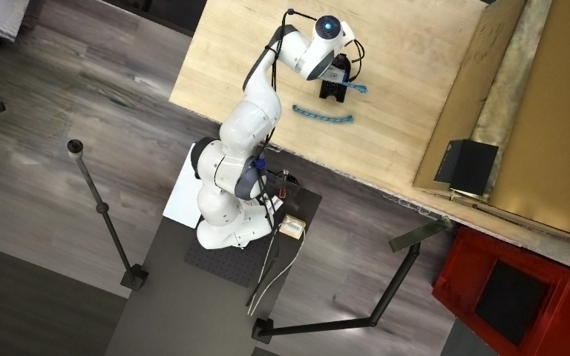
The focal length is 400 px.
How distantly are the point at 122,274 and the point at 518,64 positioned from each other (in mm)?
2308

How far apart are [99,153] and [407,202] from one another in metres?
1.904

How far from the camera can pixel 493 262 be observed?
1939mm

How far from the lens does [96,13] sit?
2.328 meters

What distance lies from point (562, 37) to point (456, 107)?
36.9cm

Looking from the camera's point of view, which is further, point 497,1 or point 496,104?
point 497,1

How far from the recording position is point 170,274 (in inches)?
67.72

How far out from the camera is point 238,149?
38.57 inches

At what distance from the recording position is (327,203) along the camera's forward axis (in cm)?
244.5

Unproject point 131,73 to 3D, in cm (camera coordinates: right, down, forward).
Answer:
(-91.3, -62.6, 235.6)

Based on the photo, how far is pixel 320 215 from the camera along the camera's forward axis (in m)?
2.448

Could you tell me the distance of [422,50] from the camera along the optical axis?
155.3 cm

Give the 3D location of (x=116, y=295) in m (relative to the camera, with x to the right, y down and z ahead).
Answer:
(-1.037, 0.726, 2.440)

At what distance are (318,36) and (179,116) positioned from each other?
4.926 ft

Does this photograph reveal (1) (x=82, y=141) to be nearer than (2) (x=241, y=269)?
No

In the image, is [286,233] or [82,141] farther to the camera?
[82,141]

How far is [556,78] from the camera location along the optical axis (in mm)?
1256
